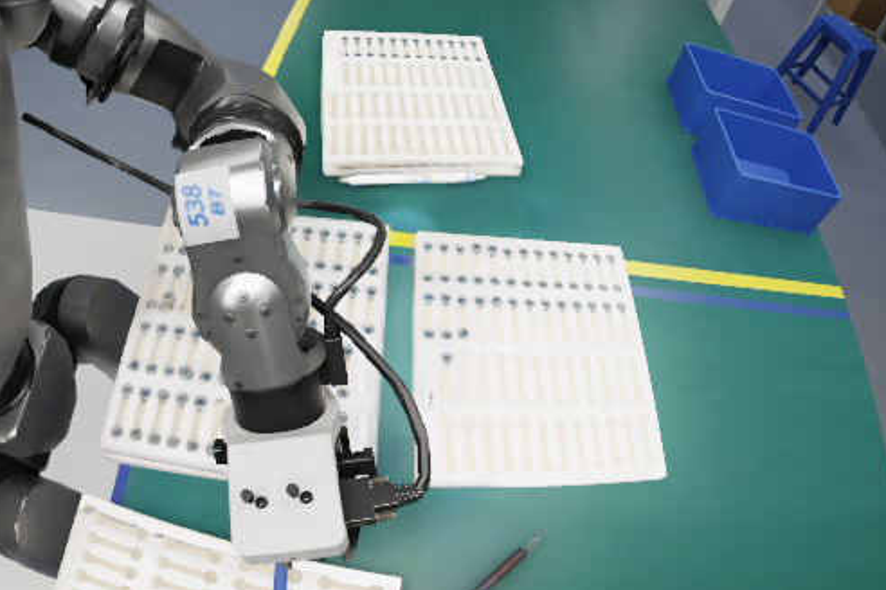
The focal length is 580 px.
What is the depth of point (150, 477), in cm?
37.9
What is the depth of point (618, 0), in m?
0.957
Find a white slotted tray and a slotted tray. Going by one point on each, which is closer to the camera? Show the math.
White slotted tray: at (191, 355), depth ≈ 43.8 cm
Slotted tray: at (465, 123), depth ≈ 64.8 cm
Compare the depths: 43.8 < 64.8
Closer: white slotted tray
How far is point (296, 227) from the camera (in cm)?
52.4
